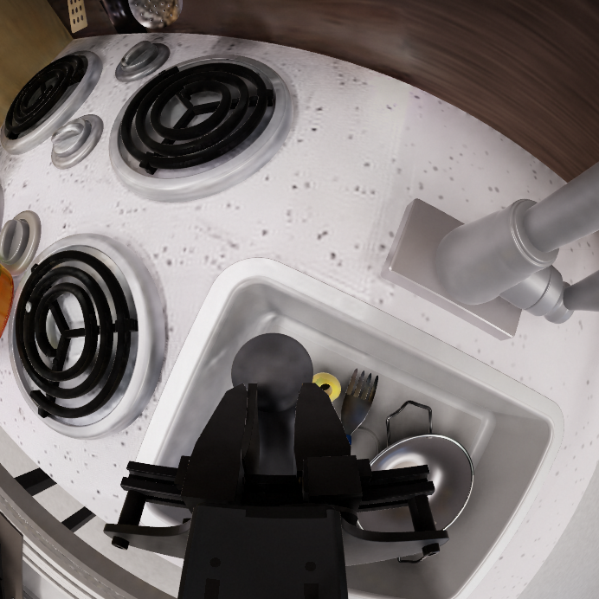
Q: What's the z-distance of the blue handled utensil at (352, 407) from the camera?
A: 21.5 cm
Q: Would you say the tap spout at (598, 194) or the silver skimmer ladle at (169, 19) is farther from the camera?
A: The silver skimmer ladle
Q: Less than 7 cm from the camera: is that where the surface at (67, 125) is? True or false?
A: False
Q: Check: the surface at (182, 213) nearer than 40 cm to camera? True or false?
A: True
